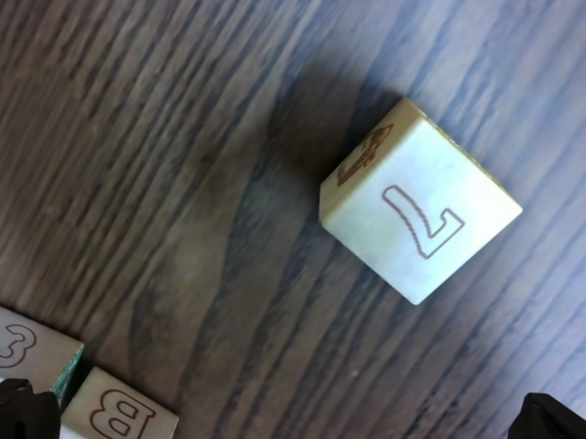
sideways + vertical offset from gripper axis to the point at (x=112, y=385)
To center the point at (x=112, y=385) on the tool axis, the gripper moves 0.049 m to the left and 0.054 m down.

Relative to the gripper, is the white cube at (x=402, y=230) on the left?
no

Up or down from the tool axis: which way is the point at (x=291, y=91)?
To aim directly at the point at (x=291, y=91), the end effector must shift, in its own frame, up.

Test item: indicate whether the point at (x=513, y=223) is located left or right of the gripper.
To reach the point at (x=513, y=223), the hand has to go right.

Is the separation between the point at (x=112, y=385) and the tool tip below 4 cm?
no

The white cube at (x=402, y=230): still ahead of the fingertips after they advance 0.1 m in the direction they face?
no

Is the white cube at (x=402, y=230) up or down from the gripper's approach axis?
To aim directly at the white cube at (x=402, y=230), the end effector must shift, in its own frame, up.

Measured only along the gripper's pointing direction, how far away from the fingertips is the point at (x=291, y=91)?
Depth-wise, along the approach, the point at (x=291, y=91) lies in front of the fingers by 0.079 m.

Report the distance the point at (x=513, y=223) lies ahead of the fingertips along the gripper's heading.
Counting only the direction the gripper points, the point at (x=513, y=223) is ahead of the jaw tips by 0.071 m.

